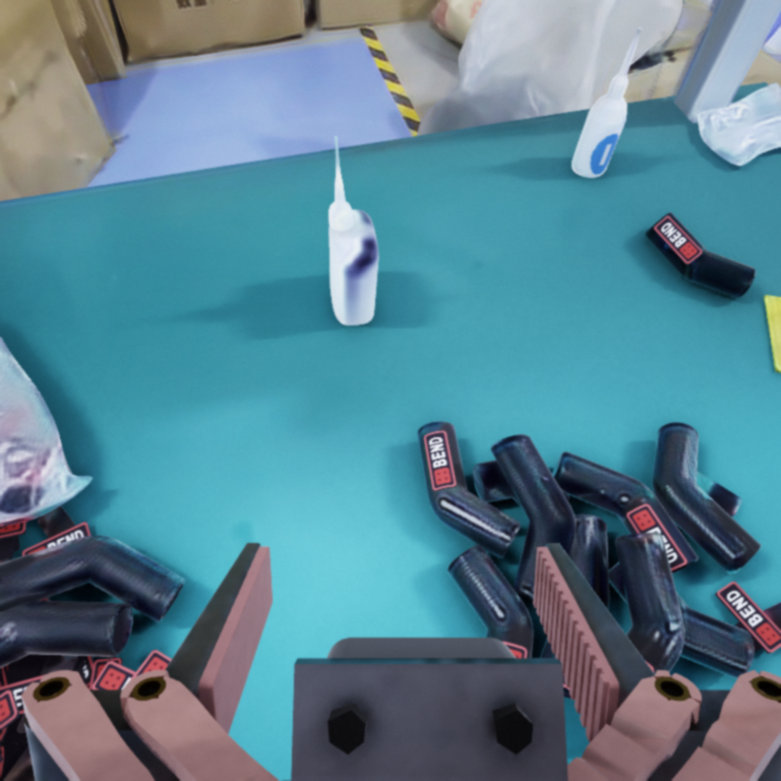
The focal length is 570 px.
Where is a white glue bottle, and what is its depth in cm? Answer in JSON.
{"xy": [348, 295], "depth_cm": 36.6}
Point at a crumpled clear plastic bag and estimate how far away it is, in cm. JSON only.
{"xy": [731, 136], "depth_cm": 49.5}
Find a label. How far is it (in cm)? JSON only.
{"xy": [752, 618], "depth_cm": 29.4}
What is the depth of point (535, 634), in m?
0.293
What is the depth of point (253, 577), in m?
0.154
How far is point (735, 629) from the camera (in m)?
0.276
